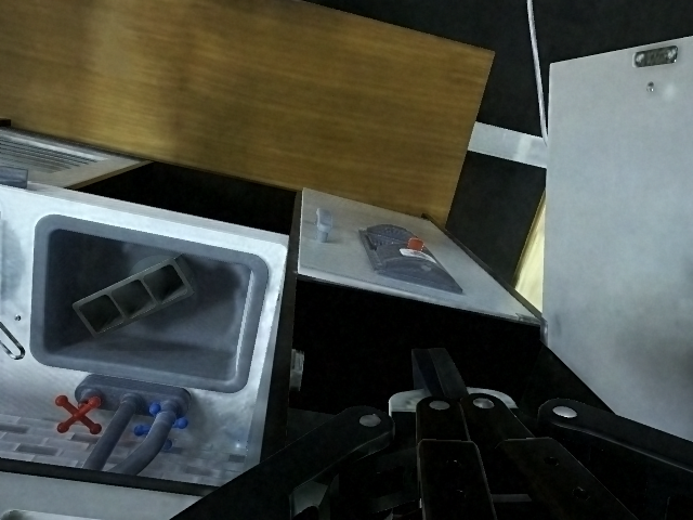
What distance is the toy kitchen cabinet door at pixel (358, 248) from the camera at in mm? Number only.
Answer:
610
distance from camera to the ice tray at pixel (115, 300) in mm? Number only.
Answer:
561
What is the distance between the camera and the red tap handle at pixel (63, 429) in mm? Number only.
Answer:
520
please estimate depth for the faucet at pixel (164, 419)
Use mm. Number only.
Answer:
467
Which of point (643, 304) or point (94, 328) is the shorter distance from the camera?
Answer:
point (643, 304)
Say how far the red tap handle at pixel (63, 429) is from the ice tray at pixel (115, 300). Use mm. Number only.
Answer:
149
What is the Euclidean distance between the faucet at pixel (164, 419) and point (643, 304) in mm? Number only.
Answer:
431
